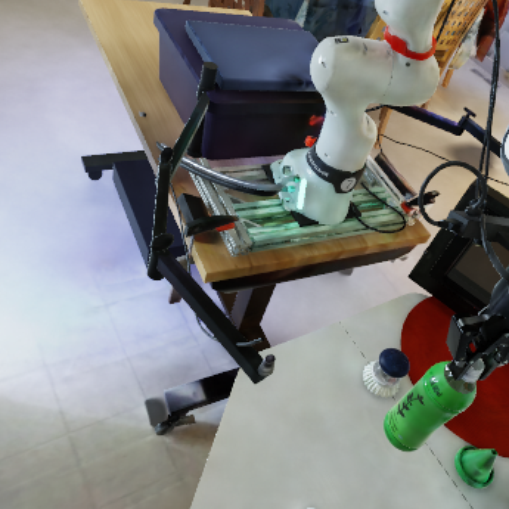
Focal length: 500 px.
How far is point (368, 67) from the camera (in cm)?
86.1
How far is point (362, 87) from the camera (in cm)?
87.9
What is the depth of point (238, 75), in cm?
110.6
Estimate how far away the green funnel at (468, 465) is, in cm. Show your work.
Actual size ≈ 6.3 cm
Edges: (454, 464), (493, 469)
Size in the image = √((493 - 454)² + (469 - 464)²) = 39 px
Distance from the camera = focal length · actual size / size in the image = 500 · 6.3 / 39 = 80.8 cm
